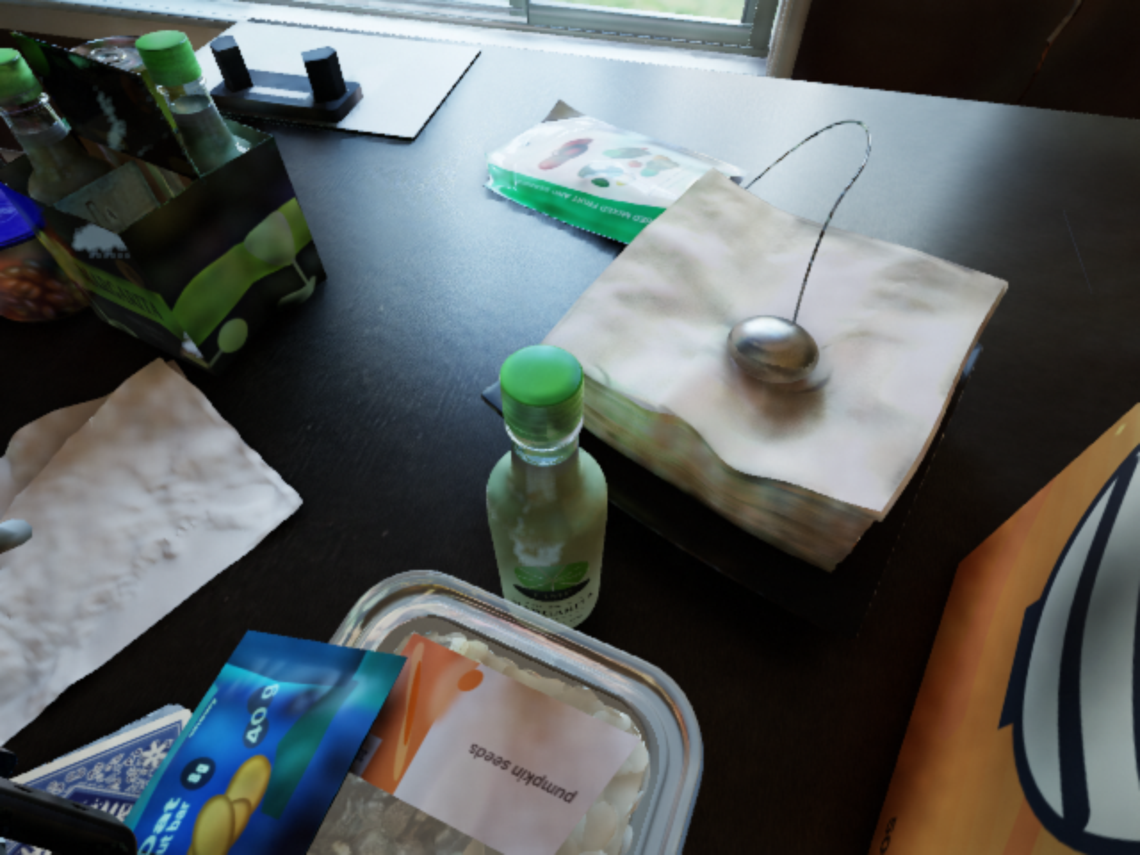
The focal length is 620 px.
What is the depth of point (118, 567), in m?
0.315
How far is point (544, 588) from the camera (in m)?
0.254
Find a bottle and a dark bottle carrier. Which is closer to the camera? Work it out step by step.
Bottle: pixel (531, 528), depth ≈ 22.3 cm
Dark bottle carrier: pixel (162, 282), depth ≈ 34.2 cm
Compare the depths: 22.3 < 34.2
Closer: bottle
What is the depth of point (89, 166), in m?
0.354
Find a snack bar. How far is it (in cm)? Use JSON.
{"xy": [237, 777], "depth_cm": 19.4}
